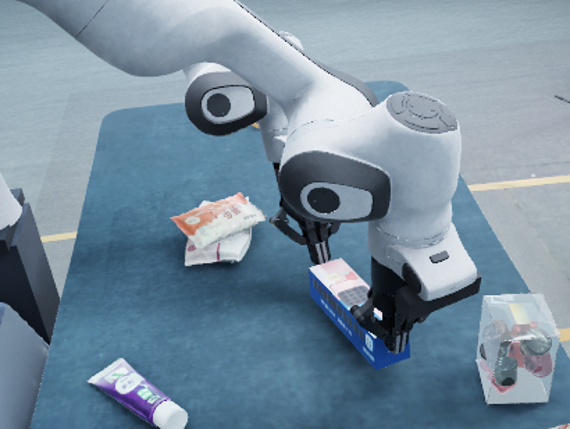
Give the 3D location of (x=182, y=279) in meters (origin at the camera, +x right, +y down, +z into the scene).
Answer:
(-0.161, 0.103, 1.195)

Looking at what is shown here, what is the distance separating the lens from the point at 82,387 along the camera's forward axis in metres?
1.02

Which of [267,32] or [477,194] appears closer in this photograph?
[267,32]

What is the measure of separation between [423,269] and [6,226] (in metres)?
0.86

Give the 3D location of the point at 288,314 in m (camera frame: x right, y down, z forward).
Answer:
(0.007, 0.148, 1.101)

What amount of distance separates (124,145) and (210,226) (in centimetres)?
46.2

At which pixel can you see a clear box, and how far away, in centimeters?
[506,322], 88.0 centimeters

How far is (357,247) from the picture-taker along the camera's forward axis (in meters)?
1.22

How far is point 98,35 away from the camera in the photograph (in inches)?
24.41

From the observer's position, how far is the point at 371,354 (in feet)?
3.05

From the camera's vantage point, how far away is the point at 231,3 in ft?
2.30

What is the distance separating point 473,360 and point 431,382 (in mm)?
71

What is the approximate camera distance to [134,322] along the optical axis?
3.674 feet

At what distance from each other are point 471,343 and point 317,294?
23.1 cm

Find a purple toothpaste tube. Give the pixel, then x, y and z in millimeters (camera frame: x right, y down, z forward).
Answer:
(111, 379), at (-227, 218, 1007)

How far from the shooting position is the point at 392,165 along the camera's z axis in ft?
2.24

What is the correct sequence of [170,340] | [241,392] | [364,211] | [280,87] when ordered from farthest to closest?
[170,340] > [241,392] > [280,87] > [364,211]

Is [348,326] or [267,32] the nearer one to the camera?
[267,32]

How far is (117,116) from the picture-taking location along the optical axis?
1718mm

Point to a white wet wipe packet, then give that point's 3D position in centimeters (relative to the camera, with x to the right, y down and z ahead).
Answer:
(225, 252), at (-9.4, 6.2, 120.6)
